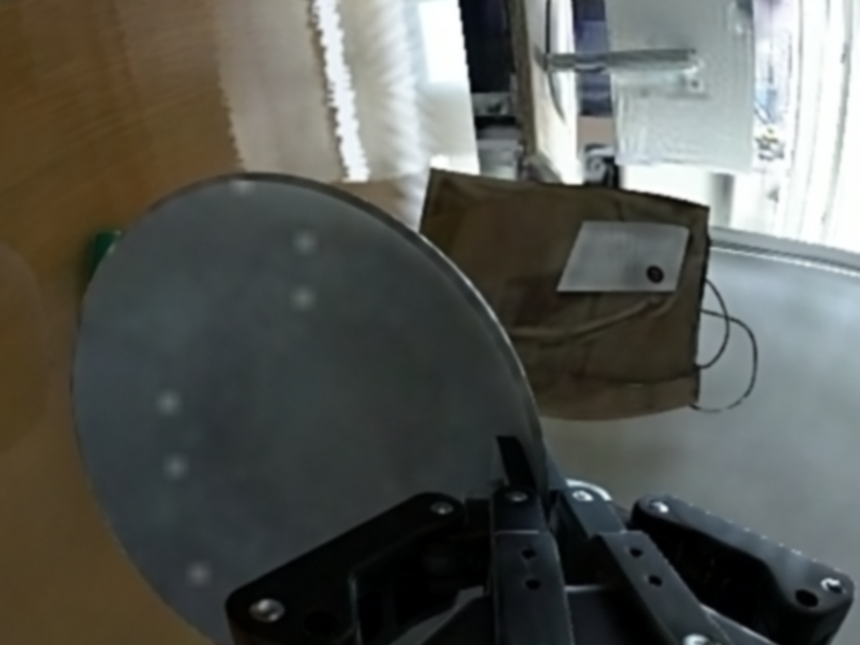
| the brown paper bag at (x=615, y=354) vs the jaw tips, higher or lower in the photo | higher |
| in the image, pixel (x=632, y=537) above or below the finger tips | below |
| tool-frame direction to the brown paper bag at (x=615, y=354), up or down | down |
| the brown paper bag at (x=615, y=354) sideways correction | right 0.17 meters |
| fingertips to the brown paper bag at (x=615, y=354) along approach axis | 0.37 meters |
